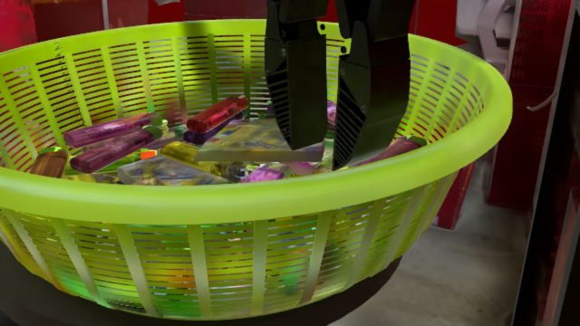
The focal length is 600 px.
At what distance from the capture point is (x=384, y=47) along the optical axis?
0.279m

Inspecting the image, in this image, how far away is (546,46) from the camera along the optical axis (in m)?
1.121

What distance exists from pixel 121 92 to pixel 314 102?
9.58 inches

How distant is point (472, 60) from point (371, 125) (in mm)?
160

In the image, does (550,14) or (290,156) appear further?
(550,14)

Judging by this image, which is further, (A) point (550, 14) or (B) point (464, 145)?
(A) point (550, 14)

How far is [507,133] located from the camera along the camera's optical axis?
3.942ft

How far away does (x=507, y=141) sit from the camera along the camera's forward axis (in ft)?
3.962

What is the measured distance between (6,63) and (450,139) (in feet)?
1.079

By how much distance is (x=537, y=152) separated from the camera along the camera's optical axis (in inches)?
47.01

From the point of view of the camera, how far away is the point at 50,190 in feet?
0.783

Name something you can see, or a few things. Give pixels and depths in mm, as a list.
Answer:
- yellow-green plastic basket (228,208): 233 mm
- red lighter (224,110): 508 mm

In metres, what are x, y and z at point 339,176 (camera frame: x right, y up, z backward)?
(0.020, -0.005, -0.247)

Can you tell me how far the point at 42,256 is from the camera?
0.299 metres

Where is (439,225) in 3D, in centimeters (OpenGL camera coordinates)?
(29.3, -12.3, -116.9)

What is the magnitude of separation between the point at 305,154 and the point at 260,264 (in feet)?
0.496

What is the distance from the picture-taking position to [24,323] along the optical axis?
35.4cm

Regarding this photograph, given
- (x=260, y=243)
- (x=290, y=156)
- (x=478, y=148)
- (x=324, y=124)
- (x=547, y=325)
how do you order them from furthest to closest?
1. (x=547, y=325)
2. (x=290, y=156)
3. (x=324, y=124)
4. (x=478, y=148)
5. (x=260, y=243)
